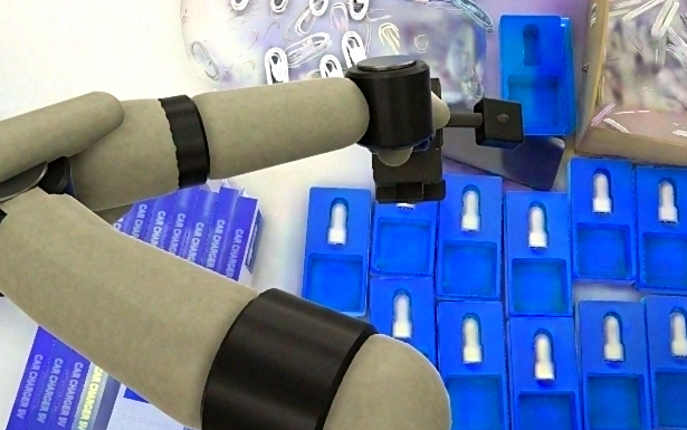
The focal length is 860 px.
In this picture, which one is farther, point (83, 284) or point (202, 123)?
point (202, 123)

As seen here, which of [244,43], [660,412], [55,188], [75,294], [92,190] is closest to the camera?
[75,294]

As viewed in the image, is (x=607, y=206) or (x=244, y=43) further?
(x=244, y=43)

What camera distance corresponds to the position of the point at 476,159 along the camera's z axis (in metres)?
1.133

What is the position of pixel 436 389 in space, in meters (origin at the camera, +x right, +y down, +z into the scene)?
(0.045, 0.084, 0.416)

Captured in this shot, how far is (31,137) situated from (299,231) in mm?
630

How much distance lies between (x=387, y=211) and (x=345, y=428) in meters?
0.716

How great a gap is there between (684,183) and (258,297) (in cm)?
82.1

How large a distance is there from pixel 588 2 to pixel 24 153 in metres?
0.920

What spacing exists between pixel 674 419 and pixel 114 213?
74.6 centimetres

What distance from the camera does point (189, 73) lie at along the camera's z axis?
3.947 ft

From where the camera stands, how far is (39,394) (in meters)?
0.992

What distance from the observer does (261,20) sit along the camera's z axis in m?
1.199

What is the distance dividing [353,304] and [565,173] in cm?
33.0

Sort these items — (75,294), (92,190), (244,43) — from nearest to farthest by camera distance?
(75,294) < (92,190) < (244,43)

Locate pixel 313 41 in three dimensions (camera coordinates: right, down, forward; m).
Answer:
(-0.041, -0.236, 1.178)

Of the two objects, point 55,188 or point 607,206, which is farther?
point 607,206

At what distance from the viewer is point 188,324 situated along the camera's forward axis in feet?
1.407

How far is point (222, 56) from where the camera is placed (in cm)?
118.7

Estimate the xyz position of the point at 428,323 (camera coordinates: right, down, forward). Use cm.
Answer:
(10.4, 13.3, 105.6)

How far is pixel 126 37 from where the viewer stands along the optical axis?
122.5cm

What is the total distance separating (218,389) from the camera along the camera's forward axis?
413mm

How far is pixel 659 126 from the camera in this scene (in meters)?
1.100
